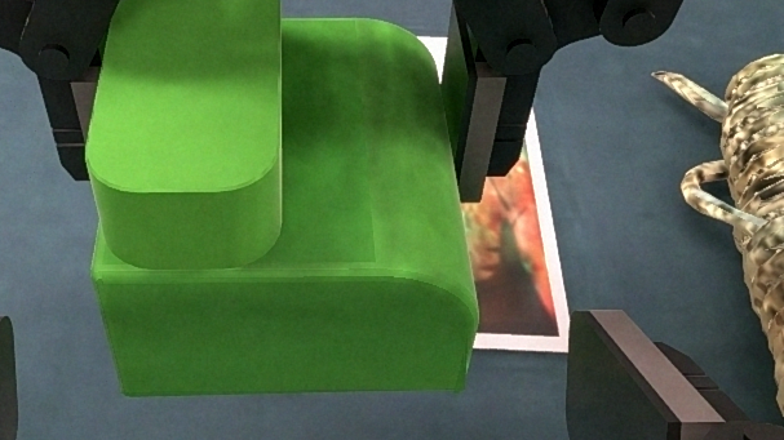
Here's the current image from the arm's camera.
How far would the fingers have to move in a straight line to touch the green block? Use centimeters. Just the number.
2.7
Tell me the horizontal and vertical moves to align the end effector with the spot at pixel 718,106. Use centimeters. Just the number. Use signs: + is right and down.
[15.3, -0.8]
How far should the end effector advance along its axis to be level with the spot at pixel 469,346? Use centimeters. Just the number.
0.9
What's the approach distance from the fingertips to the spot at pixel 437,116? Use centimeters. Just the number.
3.3
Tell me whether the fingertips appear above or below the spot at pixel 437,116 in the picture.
Below
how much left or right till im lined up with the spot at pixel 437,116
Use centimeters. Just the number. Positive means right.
2.8
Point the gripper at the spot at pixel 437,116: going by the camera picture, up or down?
up
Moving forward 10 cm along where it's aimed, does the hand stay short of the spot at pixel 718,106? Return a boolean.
True
